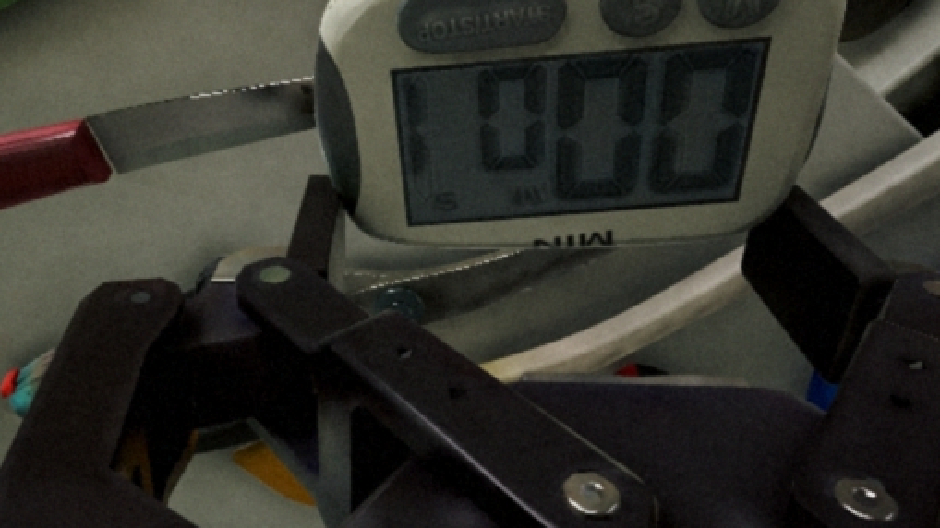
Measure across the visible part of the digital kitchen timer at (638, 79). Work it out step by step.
Actual size ~ 8.7 cm
Edges: (314, 105), (832, 65)
Apparent size = sqrt((832 - 314)**2 + (105 - 65)**2) = 520 px
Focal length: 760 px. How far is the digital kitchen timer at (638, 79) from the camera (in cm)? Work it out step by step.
Distance = focal length * actual size / apparent size = 760 * 8.7 / 520 = 12.7 cm
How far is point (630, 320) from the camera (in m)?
0.253
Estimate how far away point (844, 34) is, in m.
0.342
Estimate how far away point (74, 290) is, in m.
0.268
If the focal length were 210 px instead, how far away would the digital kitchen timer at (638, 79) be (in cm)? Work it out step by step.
Distance = focal length * actual size / apparent size = 210 * 8.7 / 520 = 3.5 cm
